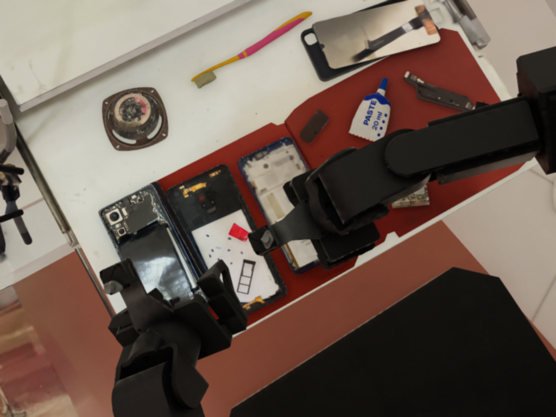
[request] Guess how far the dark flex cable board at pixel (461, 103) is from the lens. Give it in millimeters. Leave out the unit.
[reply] 1177
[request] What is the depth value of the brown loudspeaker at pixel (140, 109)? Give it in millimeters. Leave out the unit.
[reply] 1127
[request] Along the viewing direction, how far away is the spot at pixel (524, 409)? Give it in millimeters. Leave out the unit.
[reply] 1661
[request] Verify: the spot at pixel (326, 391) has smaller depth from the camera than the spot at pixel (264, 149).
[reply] no
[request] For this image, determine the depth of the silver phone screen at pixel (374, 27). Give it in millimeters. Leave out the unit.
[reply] 1184
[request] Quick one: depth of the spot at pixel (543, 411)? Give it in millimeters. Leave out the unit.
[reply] 1662
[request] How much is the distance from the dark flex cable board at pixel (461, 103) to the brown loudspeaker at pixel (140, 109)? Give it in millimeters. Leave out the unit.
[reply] 405
